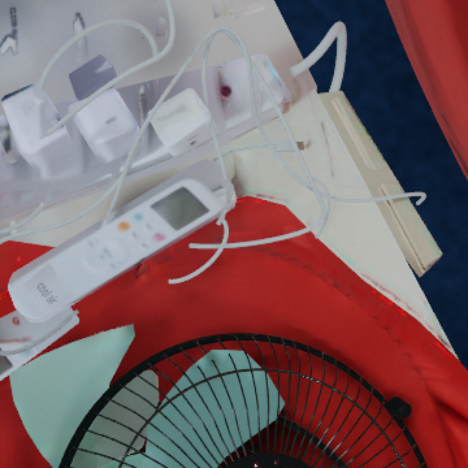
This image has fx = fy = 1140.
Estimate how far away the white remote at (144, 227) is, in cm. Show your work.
True size ~ 17.1 cm
Opposite edges: (14, 305), (225, 179)
Size in the image = sqrt((225 - 14)**2 + (305 - 179)**2) = 246 px
Depth = focal length * true size / size in the image = 1140 * 17.1 / 246 = 79.2 cm
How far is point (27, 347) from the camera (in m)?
0.787
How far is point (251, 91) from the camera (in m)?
0.811
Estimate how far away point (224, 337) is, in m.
0.784
